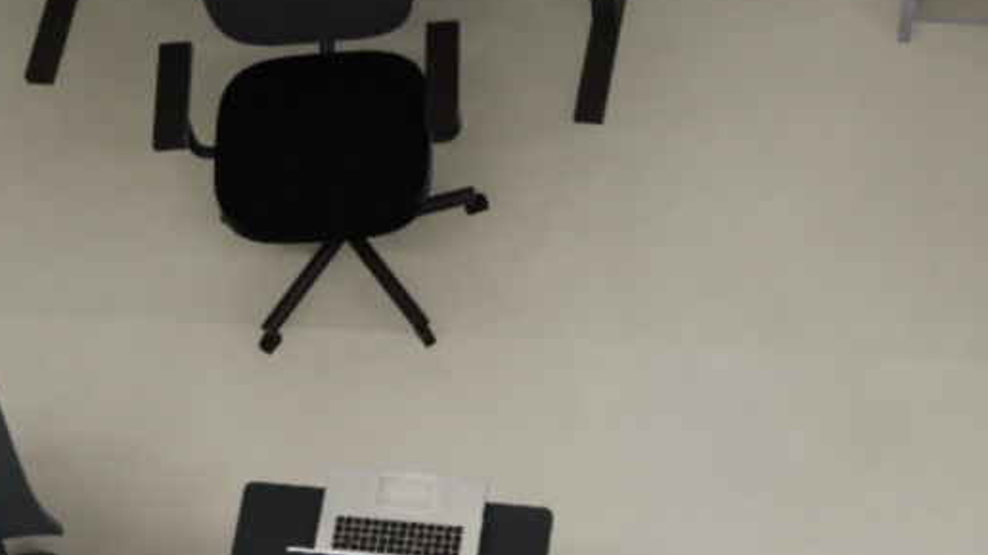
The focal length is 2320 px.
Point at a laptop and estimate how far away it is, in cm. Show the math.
Pixel: (424, 534)
Opposite edges: (319, 515), (480, 530)
Size in the image = sqrt((480 - 319)^2 + (530 - 515)^2) = 162 px
True size ≈ 30.9 cm
Depth = focal length * true size / size in the image = 2320 * 30.9 / 162 = 442.5 cm
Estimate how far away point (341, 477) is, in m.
4.459
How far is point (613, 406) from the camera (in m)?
5.229
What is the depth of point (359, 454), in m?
5.305
